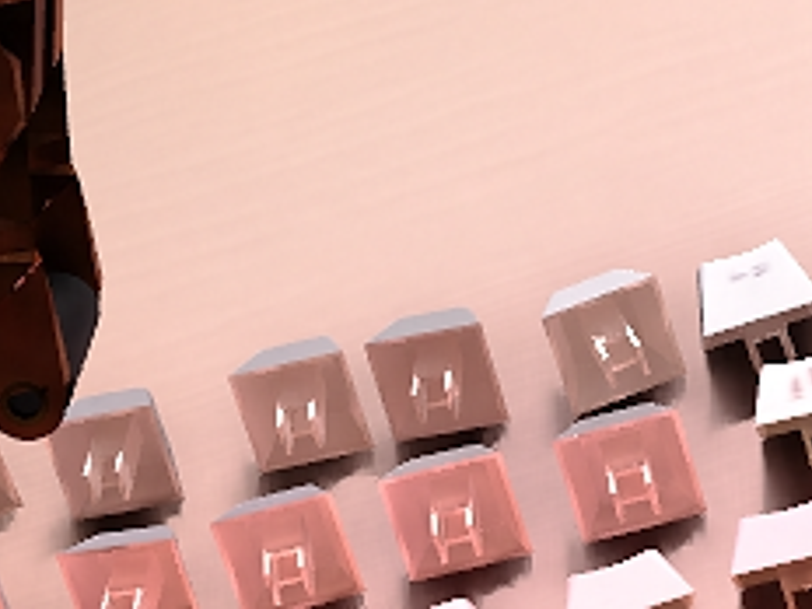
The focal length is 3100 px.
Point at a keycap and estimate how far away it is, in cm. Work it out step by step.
Pixel: (411, 362)
Edge pixels: (416, 315), (451, 430)
Apparent size = sqrt((451 - 416)^2 + (430 - 315)^2) = 120 px
True size ≈ 1.9 cm
Distance = focal length * true size / apparent size = 3100 * 1.9 / 120 = 49.1 cm
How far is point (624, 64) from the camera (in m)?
0.546
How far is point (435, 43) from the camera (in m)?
0.569
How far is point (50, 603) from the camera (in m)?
0.475
